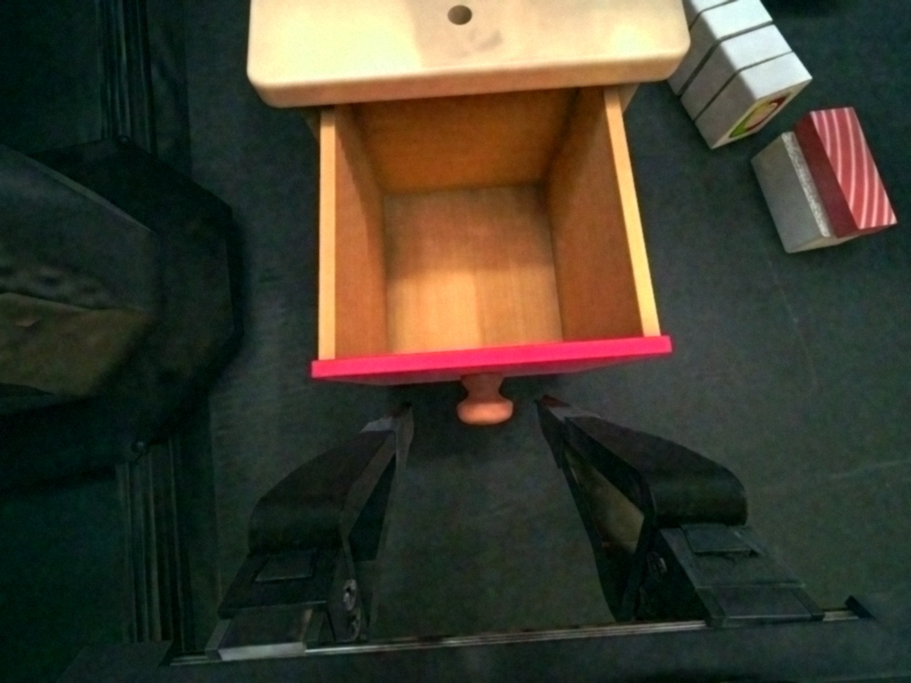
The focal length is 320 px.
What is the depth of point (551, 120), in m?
0.155
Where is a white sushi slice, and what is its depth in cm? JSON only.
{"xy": [741, 60], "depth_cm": 19.0}
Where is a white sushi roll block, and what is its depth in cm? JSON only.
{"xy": [745, 105], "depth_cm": 19.2}
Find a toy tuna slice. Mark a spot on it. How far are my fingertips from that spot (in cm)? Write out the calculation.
Where the fingertips would meet: pixel (473, 408), depth ≈ 15.2 cm
Toy tuna slice: pixel (833, 140), depth ≈ 18.4 cm
Ahead = object depth - fingertip depth = 18.4 - 15.2 = 3.2 cm
Right of the fingertips ≈ 20.7 cm
Down from the fingertips ≈ -14.5 cm
Total distance = √(ahead² + right² + down²) = √(3.2² + 20.7² + (-14.5)²) = 25.5 cm
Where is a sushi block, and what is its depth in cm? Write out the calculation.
Position in the image: (779, 169)
Edge pixels: (763, 149), (823, 247)
Span in the image = √((823 - 763)² + (247 - 149)²) = 115 px
True span ≈ 7.2 cm
Depth = focal length × true span / span in the image = 320 × 7.2 / 115 = 20.0 cm
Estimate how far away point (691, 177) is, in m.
0.219
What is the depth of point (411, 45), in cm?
10.9
